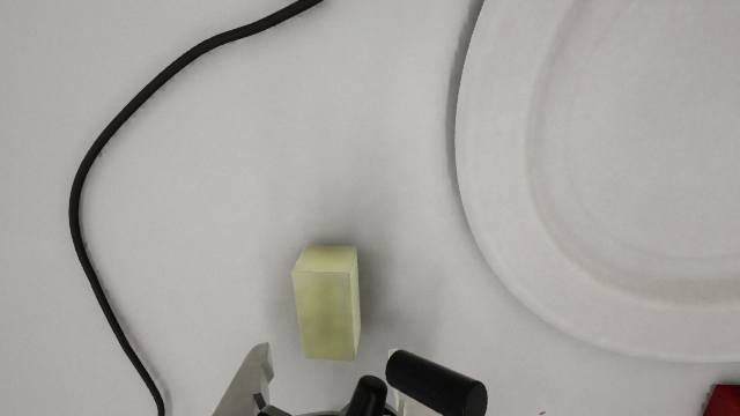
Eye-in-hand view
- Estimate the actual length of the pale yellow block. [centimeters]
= 4.3
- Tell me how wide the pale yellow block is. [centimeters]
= 2.5
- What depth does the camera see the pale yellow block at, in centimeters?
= 11.2
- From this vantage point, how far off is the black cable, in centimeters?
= 11.2
